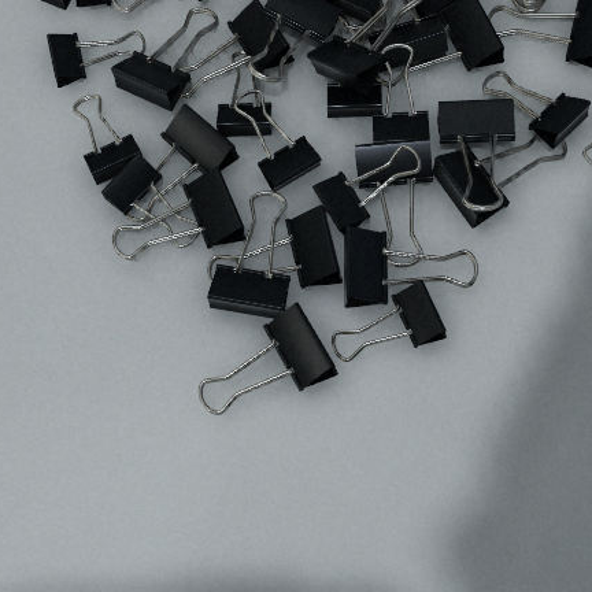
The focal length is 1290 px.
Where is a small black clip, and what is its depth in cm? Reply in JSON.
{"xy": [280, 174], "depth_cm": 43.9}
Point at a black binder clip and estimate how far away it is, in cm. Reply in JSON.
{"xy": [195, 139], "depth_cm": 44.9}
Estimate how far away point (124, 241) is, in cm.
44.6
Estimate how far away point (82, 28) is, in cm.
48.3
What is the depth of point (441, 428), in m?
0.405
